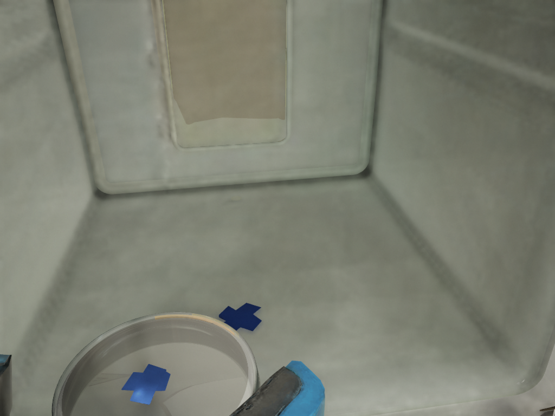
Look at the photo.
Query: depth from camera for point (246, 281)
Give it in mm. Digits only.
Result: 322
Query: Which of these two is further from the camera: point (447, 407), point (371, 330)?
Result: point (371, 330)
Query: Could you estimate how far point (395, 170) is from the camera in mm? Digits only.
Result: 404
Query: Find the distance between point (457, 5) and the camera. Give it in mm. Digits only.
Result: 284
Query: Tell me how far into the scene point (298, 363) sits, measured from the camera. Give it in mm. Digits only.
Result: 176
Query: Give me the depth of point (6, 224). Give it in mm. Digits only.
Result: 255
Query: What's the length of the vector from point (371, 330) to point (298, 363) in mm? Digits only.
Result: 114
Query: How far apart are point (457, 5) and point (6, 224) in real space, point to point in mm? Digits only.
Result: 287
